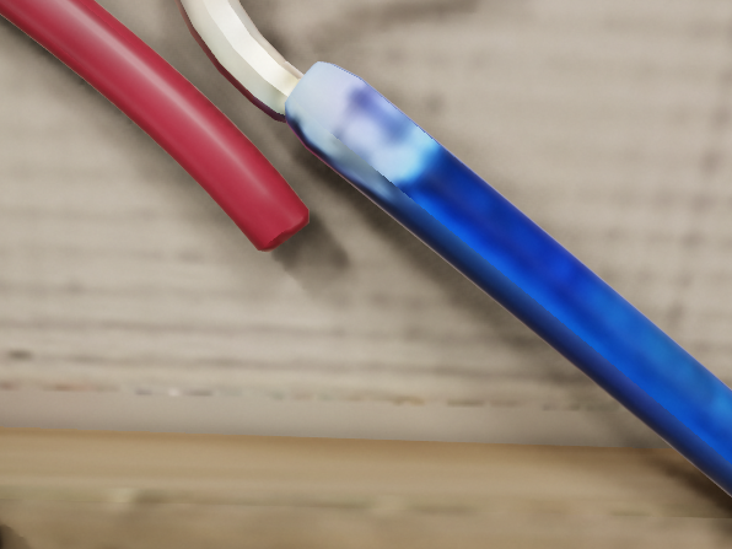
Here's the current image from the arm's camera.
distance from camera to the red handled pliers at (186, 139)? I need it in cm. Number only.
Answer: 6.8
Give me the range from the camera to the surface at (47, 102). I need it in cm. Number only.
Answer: 7.5
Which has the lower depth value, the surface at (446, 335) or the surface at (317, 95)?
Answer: surface at (317, 95)
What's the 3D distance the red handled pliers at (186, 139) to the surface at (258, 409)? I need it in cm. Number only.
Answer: 3.9
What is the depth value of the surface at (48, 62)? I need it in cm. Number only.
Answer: 7.4
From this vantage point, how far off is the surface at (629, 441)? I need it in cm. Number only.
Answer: 9.2
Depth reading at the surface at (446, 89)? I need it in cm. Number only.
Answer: 7.5
